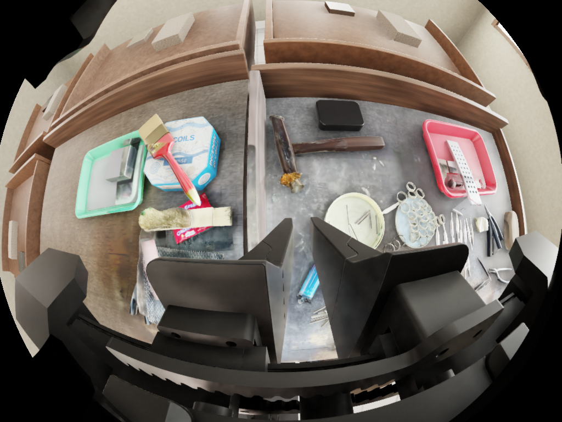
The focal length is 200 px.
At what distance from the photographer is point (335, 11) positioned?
0.448 metres

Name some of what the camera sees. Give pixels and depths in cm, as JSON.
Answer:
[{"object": "green tray", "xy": [110, 146], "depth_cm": 33.8}, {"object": "red snack packet", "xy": [190, 232], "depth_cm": 29.6}, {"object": "black case", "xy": [330, 111], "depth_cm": 34.1}, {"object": "round shallow container", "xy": [355, 200], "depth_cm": 33.1}, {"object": "hammer", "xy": [338, 144], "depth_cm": 33.0}]

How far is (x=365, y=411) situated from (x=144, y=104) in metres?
0.590

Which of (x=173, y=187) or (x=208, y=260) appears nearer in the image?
(x=208, y=260)

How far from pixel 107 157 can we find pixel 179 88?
0.246 m

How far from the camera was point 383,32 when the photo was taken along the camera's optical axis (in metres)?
0.443

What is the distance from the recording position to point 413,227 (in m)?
0.309

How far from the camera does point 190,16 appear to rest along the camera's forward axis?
0.432 meters

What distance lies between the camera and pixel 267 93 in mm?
364

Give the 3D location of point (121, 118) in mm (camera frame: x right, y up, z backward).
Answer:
(-432, 250, -373)

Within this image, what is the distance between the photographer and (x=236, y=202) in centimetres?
32.3

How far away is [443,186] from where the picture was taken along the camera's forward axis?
0.302m

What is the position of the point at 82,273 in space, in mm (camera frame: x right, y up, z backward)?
(-49, -16, -30)

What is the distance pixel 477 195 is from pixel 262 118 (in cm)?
49.1

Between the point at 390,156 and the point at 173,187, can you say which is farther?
the point at 390,156

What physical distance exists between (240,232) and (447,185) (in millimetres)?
448

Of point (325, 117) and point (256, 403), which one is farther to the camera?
point (325, 117)

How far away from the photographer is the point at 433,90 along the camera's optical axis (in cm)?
29.3
